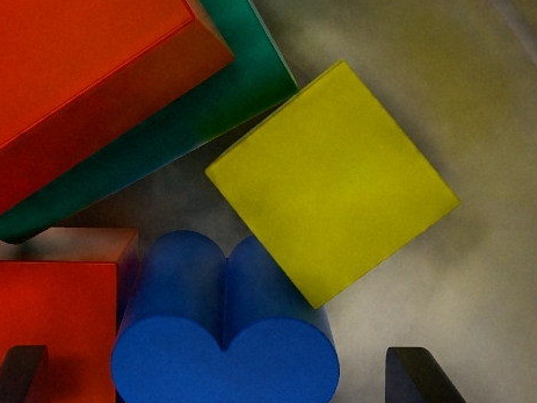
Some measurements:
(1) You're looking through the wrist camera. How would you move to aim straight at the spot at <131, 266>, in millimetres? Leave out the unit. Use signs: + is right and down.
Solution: [-16, -14]
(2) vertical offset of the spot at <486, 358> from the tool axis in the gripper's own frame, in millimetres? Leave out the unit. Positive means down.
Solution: -3
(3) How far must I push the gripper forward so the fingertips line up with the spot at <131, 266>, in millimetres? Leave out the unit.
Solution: 25
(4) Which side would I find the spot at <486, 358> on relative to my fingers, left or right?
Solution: right
